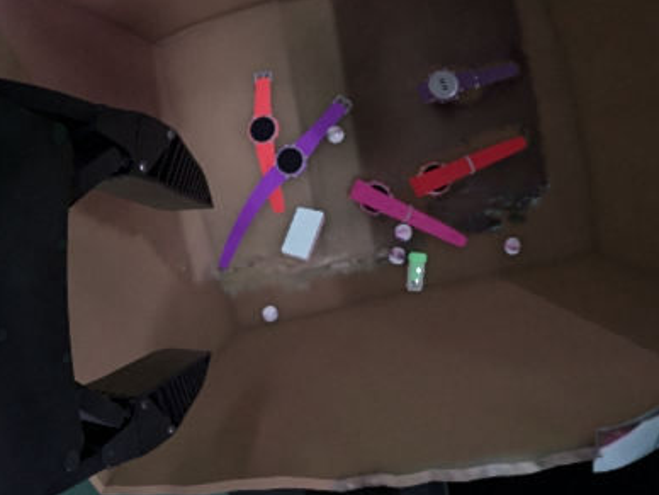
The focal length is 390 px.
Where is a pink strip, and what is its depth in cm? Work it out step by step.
Location: (372, 203)
Edge pixels: (353, 187), (465, 243)
Apparent size = √((465 − 353)² + (243 − 187)²) = 125 px
Real size ≈ 14.1 cm
Distance = focal length × real size / apparent size = 390 × 14.1 / 125 = 44.0 cm
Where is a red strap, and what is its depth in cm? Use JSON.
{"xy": [437, 179], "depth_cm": 38.8}
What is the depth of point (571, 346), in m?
0.243
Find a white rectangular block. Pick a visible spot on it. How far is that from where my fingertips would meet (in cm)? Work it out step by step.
Where the fingertips would meet: at (195, 279), depth ≈ 18.1 cm
White rectangular block: at (301, 232), depth ≈ 42.3 cm
Ahead = object depth − fingertip depth = 42.3 − 18.1 = 24.2 cm
Right of the fingertips ≈ 2.4 cm
Down from the fingertips ≈ -6.9 cm
Distance = √(ahead² + right² + down²) = √(24.2² + 2.4² + (-6.9)²) = 25.3 cm
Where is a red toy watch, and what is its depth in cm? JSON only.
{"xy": [260, 136], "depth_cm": 41.3}
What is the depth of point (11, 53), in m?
0.176
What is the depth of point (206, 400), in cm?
31.4
